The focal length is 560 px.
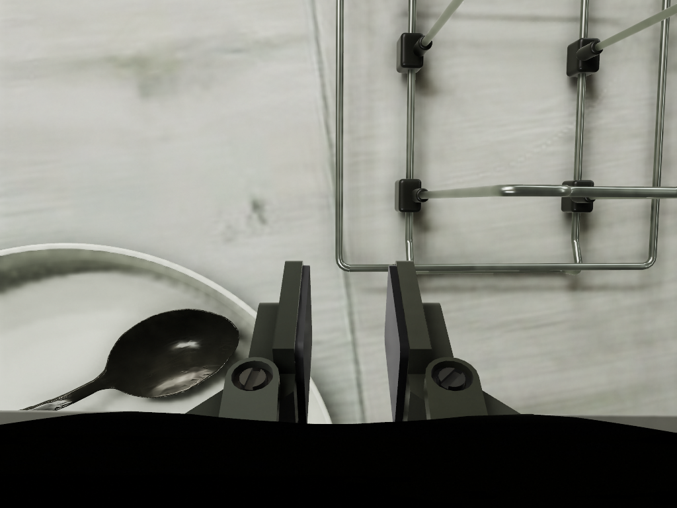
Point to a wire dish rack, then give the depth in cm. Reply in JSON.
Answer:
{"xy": [586, 59], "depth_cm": 26.5}

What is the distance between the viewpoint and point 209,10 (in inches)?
10.58

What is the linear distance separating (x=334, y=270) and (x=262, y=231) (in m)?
0.041

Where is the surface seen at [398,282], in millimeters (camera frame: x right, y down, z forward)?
(16, 8, 154)

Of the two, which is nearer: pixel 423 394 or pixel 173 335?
pixel 423 394

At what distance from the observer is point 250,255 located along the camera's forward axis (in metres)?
0.281

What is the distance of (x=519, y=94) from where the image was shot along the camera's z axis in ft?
0.935

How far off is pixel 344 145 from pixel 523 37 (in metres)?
0.106

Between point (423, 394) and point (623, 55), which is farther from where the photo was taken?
point (623, 55)

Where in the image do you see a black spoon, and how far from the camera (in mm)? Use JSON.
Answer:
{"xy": [186, 356], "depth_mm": 277}

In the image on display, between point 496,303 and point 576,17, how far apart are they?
0.494 ft

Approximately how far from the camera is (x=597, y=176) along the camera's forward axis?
29.2 centimetres

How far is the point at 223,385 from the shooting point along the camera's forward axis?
0.926 ft

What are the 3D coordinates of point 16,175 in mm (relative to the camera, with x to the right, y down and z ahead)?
(-154, -37, 268)

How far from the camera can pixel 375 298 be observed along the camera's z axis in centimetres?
28.8

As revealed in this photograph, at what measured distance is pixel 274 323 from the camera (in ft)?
0.492

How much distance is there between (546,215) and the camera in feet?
0.958

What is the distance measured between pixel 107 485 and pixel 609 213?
316mm

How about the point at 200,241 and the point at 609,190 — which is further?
the point at 200,241
